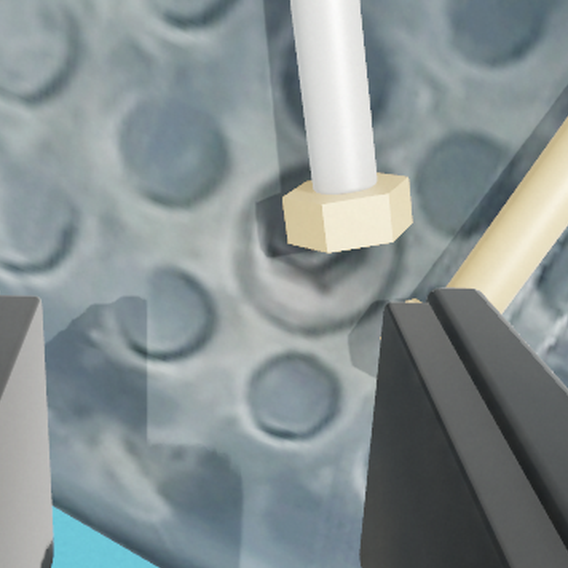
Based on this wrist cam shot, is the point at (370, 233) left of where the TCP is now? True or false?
False.
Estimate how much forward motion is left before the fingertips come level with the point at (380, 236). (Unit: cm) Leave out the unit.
5
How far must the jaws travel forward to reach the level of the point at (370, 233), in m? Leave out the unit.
0.05
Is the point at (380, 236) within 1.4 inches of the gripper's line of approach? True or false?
True.
